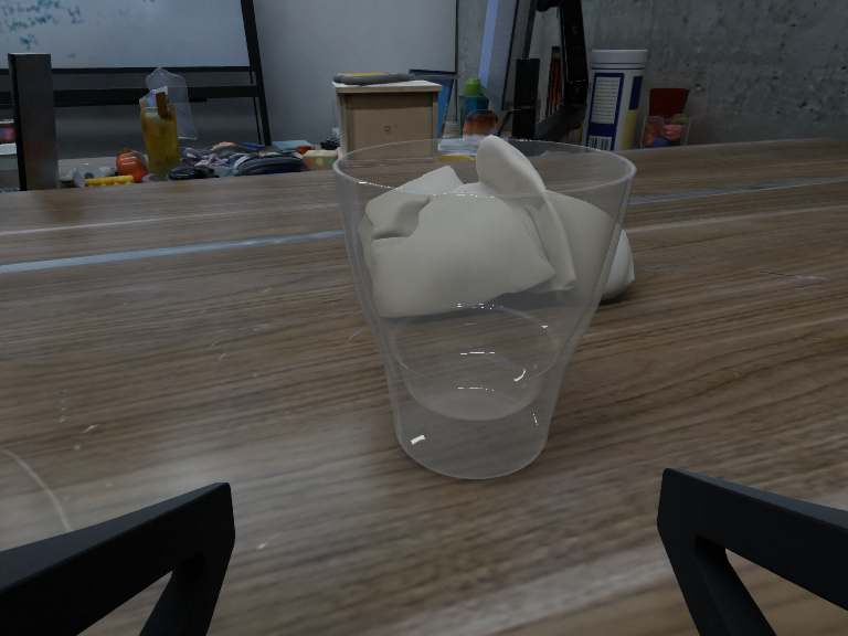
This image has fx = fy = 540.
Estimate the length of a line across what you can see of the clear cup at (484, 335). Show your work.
Actual size ≈ 12.9 cm
Edges: (484, 138), (484, 478)
Size in pixels = 478 - 138 = 340 px
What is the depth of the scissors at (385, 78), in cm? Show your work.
Actual size ≈ 18.3 cm
Edges: (332, 78), (451, 78)
Size in pixels = 451 - 332 = 119 px
Distance from the camera = focal length × actual size / size in pixels = 540 × 18.3 / 119 = 83.0 cm
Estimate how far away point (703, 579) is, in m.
0.09
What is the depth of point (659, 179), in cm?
63.0
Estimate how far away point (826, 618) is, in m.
0.14
